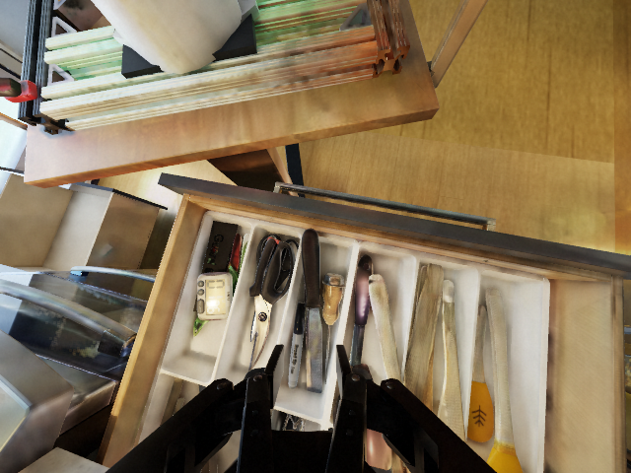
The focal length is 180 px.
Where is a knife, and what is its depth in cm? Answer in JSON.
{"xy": [314, 339], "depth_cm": 31.2}
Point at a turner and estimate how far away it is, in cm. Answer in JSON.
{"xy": [360, 331], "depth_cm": 32.0}
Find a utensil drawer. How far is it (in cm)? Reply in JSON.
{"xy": [600, 402], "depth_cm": 22.2}
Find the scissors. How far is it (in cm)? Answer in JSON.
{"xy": [270, 295], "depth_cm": 32.4}
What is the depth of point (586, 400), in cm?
23.3
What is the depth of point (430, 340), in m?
0.304
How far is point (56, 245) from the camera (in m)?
1.123
